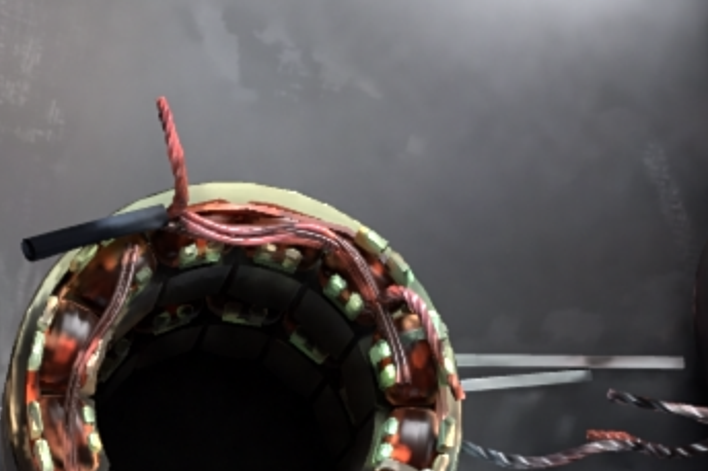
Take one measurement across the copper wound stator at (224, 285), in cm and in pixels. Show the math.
True size ≈ 10.2 cm
Opposite edges: (39, 285), (421, 285)
Size in the image = 421 - 39 = 382 px
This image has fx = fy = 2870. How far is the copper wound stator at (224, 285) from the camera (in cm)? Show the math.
Depth = focal length × true size / size in the image = 2870 × 10.2 / 382 = 76.6 cm
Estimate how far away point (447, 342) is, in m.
0.760
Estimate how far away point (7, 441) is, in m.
0.754
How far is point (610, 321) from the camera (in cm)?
87.4
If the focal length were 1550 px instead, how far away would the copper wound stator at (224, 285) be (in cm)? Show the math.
Depth = focal length × true size / size in the image = 1550 × 10.2 / 382 = 41.4 cm
